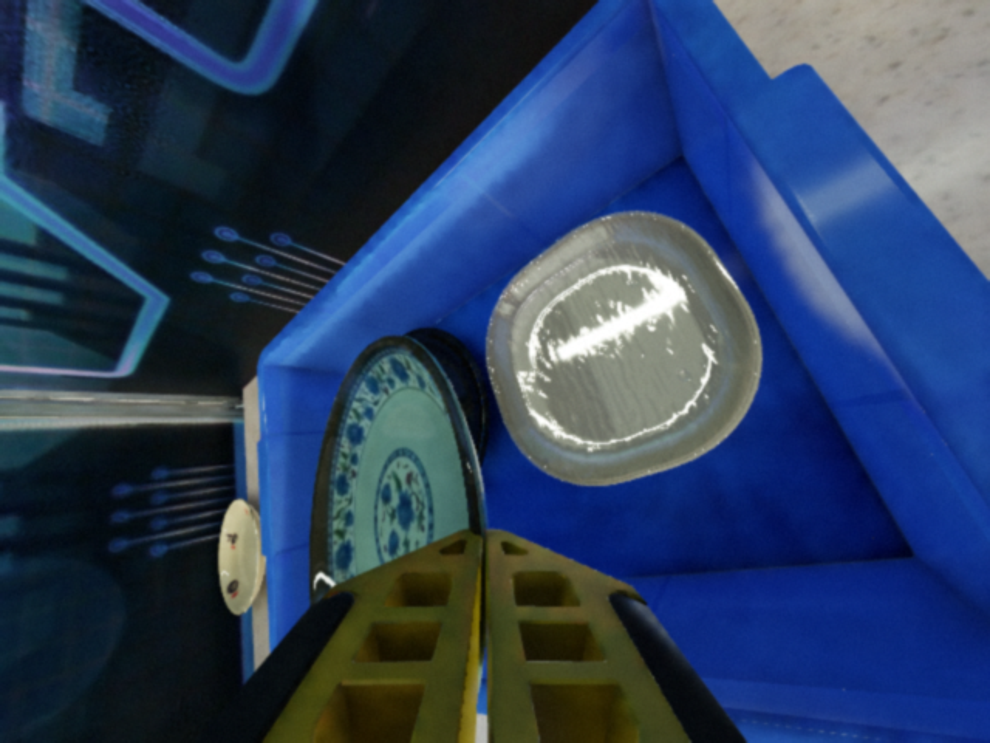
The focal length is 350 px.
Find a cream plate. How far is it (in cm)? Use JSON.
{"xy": [238, 590], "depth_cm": 50.3}
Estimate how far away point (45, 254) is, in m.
0.293
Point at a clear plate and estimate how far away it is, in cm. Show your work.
Position in the image: (617, 339)
Endpoints: (499, 411), (739, 291)
Apparent span = sqrt((739 - 499)^2 + (411 - 291)^2) = 268 px
True span: about 14.3 cm
Depth = focal length * true span / apparent span = 350 * 14.3 / 268 = 18.7 cm
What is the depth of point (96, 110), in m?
0.218
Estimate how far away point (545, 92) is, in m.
0.149
